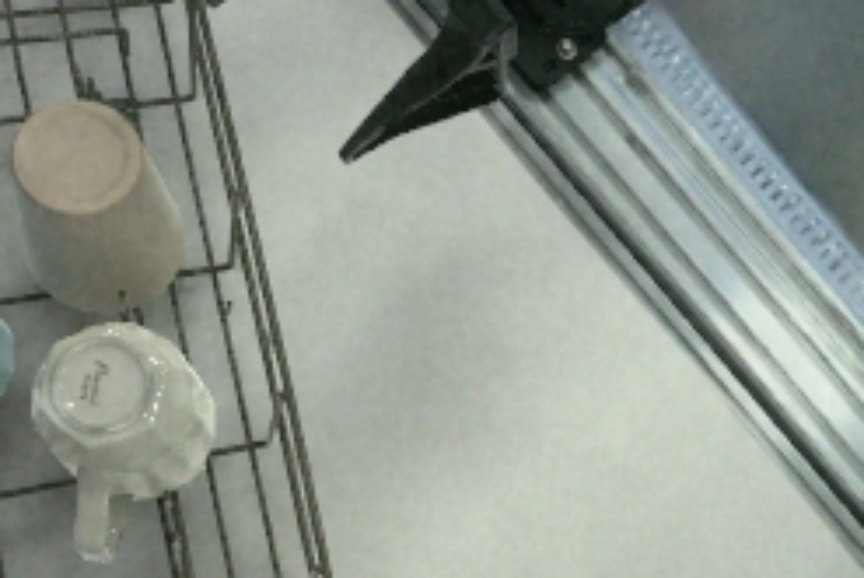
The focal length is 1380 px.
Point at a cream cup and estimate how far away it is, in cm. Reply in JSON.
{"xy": [134, 450], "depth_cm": 67.2}
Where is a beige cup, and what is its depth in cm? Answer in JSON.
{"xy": [103, 190], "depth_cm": 66.9}
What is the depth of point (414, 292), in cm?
88.8
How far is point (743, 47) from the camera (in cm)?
101.2
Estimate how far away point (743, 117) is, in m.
0.997
